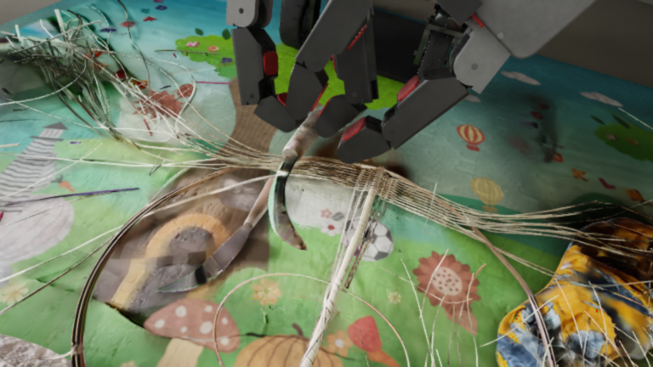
> what is distance of pixel column 644, row 336 to the camera
In mm, please.
495 mm.
> Guess how far the knife at column 232, row 251 is from the lens. In mm, please.
523 mm.
> What's the distance to pixel column 601, row 144 from the camera position? In mm, please.
843 mm.
> Where along the depth axis is pixel column 56, row 63, counting from the camera? In mm, please.
734 mm.
